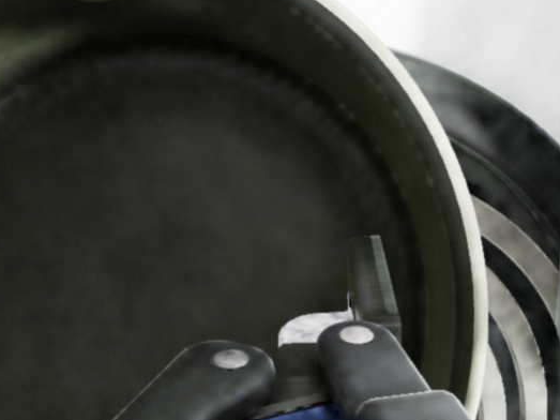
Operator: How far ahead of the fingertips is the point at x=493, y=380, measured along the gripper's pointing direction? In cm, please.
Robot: around 6.0 cm
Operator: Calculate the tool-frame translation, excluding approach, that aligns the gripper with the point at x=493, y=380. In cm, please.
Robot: 2.3 cm right, 6.0 cm down
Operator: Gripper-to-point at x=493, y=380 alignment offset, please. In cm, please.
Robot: 2.3 cm right, 6.0 cm down
